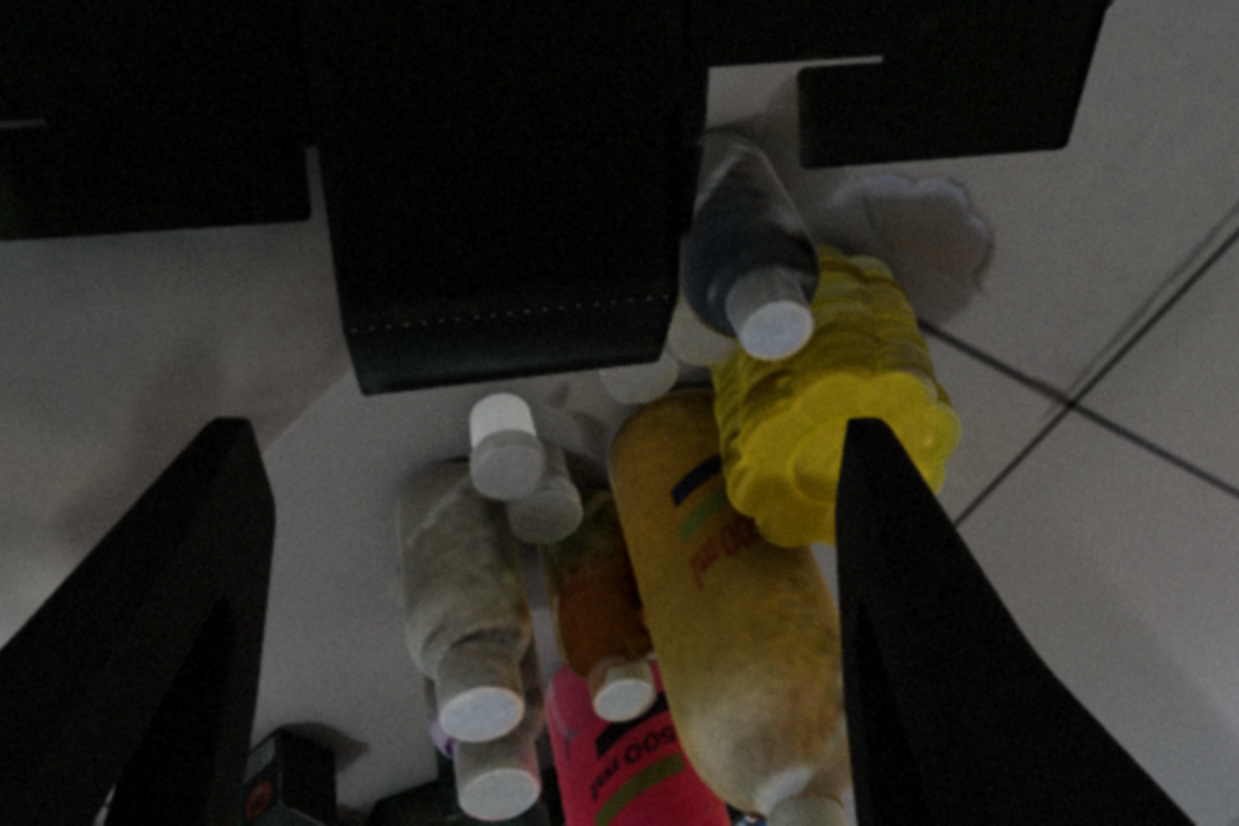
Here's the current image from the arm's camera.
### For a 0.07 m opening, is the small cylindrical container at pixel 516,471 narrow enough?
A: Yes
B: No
A

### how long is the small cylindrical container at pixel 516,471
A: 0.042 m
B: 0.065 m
A

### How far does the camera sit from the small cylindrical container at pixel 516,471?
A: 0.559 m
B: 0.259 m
A

